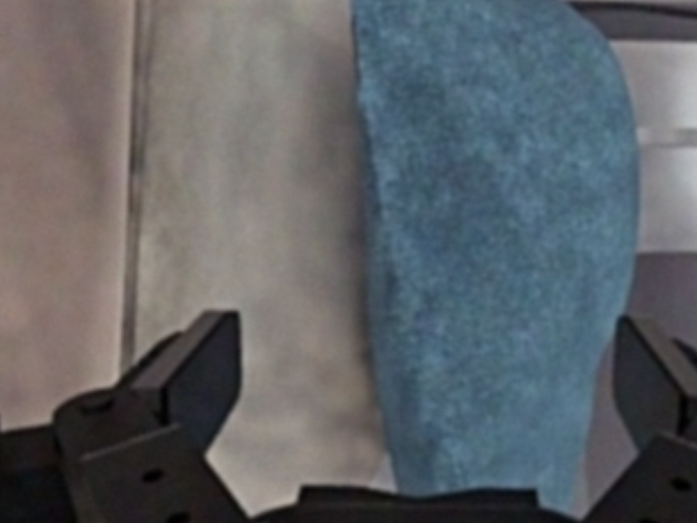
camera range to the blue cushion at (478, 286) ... 23.6 centimeters
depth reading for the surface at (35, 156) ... 18.9 centimeters
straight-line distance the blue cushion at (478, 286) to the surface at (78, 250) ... 13.8 centimeters
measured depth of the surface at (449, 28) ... 17.5 centimeters
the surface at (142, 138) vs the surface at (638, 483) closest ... the surface at (638, 483)
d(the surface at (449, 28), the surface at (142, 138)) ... 18.5 centimeters
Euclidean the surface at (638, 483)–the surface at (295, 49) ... 28.9 centimeters
